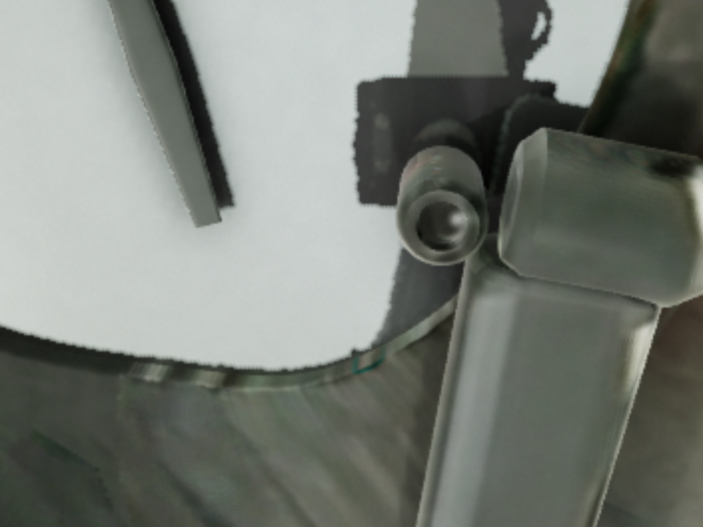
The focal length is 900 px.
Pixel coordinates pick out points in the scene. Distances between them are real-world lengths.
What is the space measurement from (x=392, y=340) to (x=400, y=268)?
0.82 inches

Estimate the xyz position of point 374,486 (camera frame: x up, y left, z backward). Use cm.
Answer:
(-6.2, -0.6, -25.2)

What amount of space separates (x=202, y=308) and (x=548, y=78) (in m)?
0.108

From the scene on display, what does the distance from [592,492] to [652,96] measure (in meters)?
0.093

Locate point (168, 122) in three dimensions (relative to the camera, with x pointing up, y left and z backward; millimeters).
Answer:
(34, 44, -216)

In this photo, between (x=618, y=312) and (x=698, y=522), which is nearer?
(x=618, y=312)

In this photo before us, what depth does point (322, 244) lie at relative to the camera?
234 millimetres

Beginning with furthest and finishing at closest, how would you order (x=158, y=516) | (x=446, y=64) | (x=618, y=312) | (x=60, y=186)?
(x=158, y=516)
(x=60, y=186)
(x=446, y=64)
(x=618, y=312)

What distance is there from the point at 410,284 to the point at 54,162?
96 millimetres

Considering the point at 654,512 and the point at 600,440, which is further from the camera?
the point at 654,512

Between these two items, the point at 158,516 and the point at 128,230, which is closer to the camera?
the point at 128,230

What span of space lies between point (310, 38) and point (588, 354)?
3.85 inches

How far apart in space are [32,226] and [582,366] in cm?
14.5

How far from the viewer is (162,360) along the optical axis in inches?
9.88

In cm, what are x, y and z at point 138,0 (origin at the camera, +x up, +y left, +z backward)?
(6.0, 4.8, -20.6)

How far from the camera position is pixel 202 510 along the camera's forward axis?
10.23 inches

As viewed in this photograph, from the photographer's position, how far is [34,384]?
0.250 meters

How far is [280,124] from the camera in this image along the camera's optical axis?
22.3cm

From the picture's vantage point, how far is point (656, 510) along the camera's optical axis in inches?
9.71

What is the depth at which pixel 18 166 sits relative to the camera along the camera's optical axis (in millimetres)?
234

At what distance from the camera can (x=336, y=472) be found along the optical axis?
9.88 inches

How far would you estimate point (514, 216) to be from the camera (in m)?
0.187

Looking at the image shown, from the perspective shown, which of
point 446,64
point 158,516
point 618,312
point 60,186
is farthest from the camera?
point 158,516
